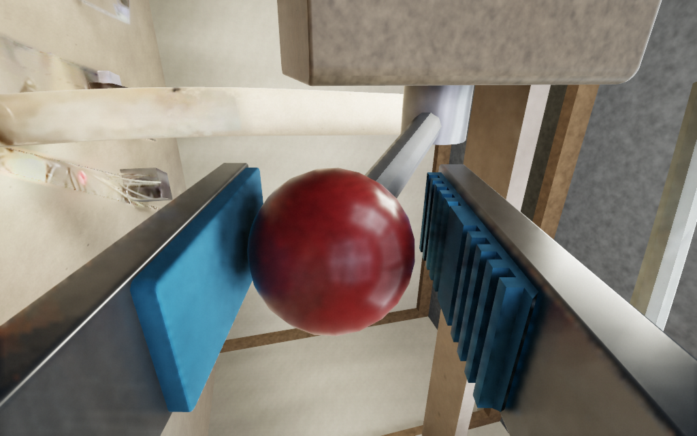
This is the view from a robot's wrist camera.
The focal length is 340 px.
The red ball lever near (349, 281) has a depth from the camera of 51 mm.
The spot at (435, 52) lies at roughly 83 mm from the camera.
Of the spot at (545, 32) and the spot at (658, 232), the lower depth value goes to the spot at (545, 32).
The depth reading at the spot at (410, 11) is 78 mm.
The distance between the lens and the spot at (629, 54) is 97 mm.
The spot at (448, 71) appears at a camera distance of 86 mm.
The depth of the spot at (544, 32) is 88 mm.
